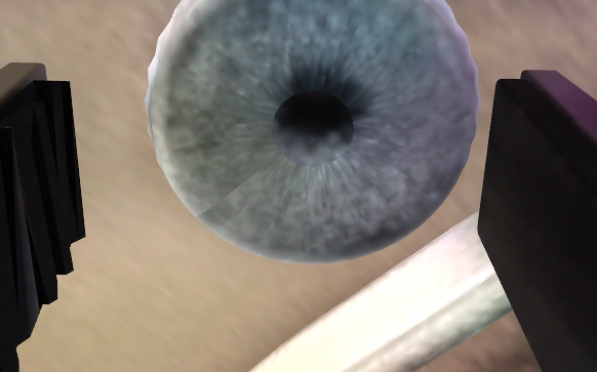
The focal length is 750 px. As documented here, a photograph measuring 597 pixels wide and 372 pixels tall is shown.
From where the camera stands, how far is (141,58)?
0.114 meters

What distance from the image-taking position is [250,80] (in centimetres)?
8.9

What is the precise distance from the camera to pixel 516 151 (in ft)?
0.239

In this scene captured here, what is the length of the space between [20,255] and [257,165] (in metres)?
0.035

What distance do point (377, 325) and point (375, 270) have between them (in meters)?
0.021

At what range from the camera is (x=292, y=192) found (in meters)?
0.095

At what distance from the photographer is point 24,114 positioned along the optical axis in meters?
0.068

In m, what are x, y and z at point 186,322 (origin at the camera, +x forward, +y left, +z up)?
(0.136, 0.020, -0.025)

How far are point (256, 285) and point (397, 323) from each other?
0.033m

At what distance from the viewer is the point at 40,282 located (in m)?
0.072

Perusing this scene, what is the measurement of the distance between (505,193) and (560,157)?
16mm

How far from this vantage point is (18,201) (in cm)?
6.4

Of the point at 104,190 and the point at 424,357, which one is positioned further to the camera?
the point at 104,190

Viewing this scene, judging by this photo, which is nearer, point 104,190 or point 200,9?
point 200,9

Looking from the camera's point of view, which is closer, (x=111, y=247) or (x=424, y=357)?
(x=424, y=357)

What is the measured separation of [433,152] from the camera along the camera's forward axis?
0.304 feet

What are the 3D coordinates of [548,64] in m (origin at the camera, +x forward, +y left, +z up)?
(0.112, -0.038, 0.018)

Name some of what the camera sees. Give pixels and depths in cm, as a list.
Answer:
- ribbed round knob [351, 110]: 9.0 cm
